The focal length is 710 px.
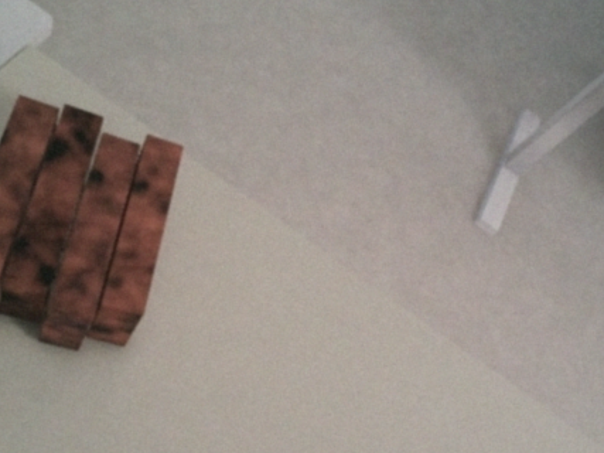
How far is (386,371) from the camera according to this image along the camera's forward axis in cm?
95.7

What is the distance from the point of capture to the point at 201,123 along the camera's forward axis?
6.531 ft

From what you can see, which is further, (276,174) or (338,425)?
(276,174)

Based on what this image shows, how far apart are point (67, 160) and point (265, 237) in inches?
11.65

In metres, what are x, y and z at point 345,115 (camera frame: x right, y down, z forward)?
(0.138, -0.348, 2.239)

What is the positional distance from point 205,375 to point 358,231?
4.042ft

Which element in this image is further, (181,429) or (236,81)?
(236,81)

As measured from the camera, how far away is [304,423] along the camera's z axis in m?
0.87

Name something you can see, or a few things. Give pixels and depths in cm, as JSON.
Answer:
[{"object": "brick", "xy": [84, 290], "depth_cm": 72.9}]

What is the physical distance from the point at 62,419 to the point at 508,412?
615 millimetres

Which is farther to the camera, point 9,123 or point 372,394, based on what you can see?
point 372,394

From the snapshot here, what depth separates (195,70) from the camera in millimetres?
2075

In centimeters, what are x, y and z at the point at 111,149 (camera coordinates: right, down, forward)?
(-22.1, -8.9, 82.3)

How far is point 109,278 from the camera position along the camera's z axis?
74.7 cm

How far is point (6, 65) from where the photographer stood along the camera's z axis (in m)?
0.94

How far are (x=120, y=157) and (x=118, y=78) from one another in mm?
1206

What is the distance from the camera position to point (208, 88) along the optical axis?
2062 millimetres

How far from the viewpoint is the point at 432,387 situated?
97.5 centimetres
